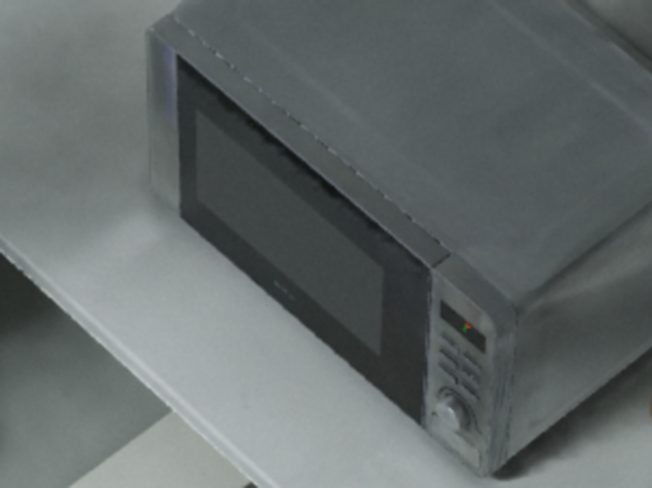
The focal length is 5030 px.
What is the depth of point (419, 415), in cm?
441.1
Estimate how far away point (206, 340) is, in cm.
450.0
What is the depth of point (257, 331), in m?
4.50
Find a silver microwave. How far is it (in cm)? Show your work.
Location: (504, 165)
Edge pixels: (296, 317), (566, 6)
Apparent span = sqrt((566 - 296)^2 + (317 - 6)^2) = 412 px
Actual span: about 36.6 cm
Depth = focal length * actual span / apparent span = 5030 * 36.6 / 412 = 446.8 cm
